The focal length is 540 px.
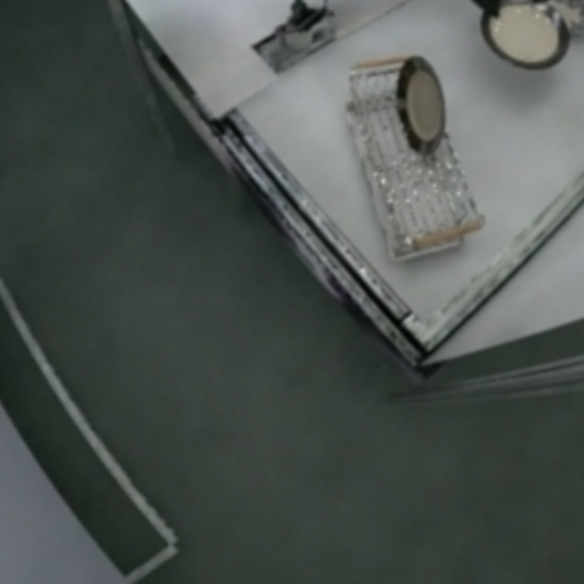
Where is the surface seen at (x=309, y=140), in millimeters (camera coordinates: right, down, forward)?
(40, -370, 1294)

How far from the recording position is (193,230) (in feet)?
6.707

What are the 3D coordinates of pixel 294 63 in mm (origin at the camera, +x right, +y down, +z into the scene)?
(-4, -600, 1345)

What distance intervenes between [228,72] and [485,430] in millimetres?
1491

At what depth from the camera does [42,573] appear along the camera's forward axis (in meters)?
0.878

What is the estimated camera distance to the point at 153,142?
2124 mm

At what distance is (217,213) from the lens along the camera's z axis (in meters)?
2.058

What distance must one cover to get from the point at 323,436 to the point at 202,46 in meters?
1.324

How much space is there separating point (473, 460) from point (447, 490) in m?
0.147

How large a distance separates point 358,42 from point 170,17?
54.5cm

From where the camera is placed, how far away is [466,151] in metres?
1.285

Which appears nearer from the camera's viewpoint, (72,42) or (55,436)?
(55,436)

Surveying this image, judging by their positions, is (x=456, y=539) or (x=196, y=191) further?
(x=196, y=191)

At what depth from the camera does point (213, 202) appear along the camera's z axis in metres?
2.067

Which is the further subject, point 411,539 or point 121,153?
point 121,153

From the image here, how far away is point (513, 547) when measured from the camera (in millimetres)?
1774

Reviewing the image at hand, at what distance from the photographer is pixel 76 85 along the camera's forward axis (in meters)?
2.186
